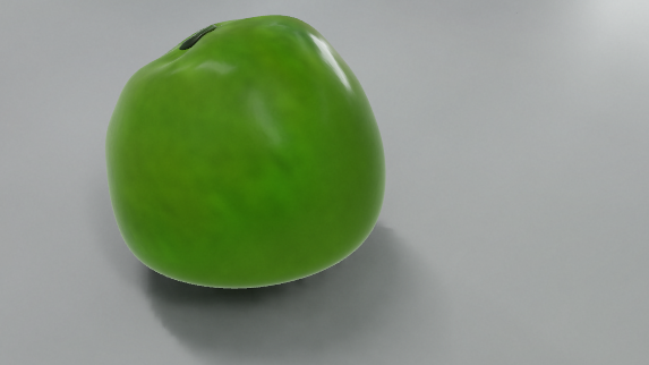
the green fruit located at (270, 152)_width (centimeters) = 7.4
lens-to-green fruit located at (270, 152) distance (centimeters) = 16.3
